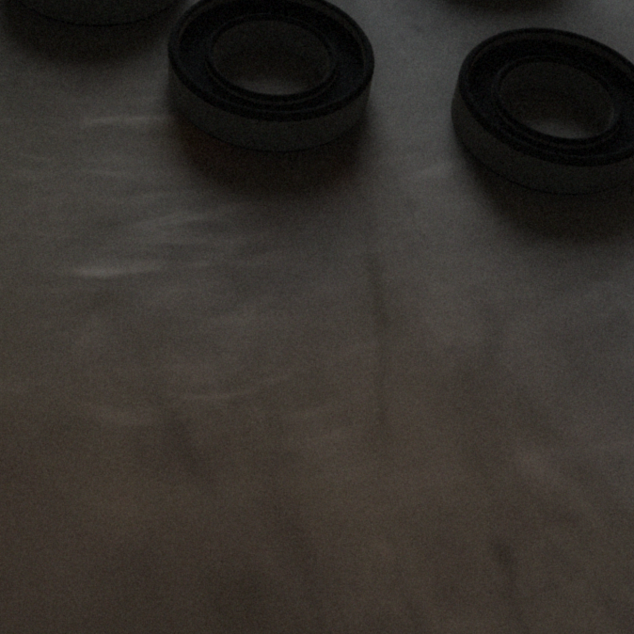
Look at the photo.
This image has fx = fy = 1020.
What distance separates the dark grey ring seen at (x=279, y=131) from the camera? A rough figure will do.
0.35 m
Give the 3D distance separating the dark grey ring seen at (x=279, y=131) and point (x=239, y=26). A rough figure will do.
0.06 m
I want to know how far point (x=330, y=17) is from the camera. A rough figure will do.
0.39 m
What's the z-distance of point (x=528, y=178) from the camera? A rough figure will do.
0.36 m
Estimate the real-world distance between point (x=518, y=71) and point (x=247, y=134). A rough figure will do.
0.11 m
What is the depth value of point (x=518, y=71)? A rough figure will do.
0.39 m
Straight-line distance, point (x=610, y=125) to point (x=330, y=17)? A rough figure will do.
0.11 m
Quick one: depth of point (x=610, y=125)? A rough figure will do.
0.37 m
